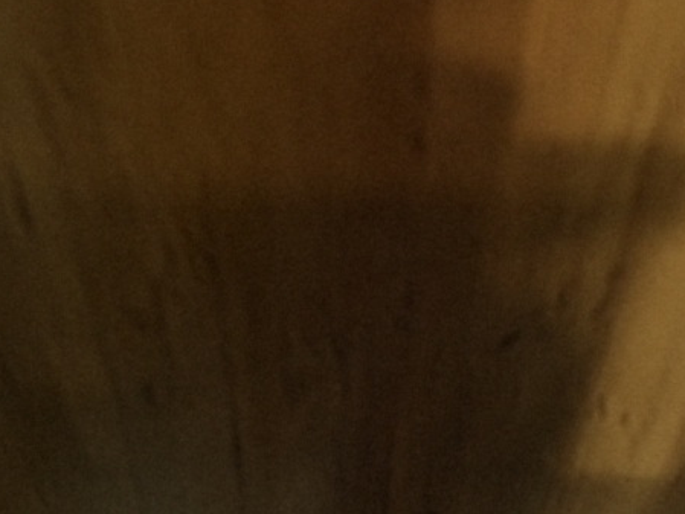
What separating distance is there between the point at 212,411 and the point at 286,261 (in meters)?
0.025

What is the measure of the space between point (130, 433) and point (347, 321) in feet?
0.103

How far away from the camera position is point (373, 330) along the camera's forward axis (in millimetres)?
98

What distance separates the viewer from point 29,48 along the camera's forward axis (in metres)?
0.077

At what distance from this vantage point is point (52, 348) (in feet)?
0.347

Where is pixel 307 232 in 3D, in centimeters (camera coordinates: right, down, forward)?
(-0.3, -0.2, 8.9)

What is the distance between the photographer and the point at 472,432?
10.9 centimetres

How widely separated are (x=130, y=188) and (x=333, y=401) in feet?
0.105

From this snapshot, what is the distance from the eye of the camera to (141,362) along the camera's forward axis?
0.106 metres

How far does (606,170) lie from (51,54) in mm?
40

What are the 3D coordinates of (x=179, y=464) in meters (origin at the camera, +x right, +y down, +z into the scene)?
(-0.017, 0.022, 0.120)

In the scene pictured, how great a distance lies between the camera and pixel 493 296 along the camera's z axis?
9.2 cm

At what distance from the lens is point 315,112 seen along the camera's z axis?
78mm

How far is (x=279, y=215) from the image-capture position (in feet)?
0.287

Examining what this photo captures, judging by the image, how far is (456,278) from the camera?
0.091 metres

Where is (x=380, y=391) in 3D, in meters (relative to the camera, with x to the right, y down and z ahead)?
(0.004, 0.013, 0.105)
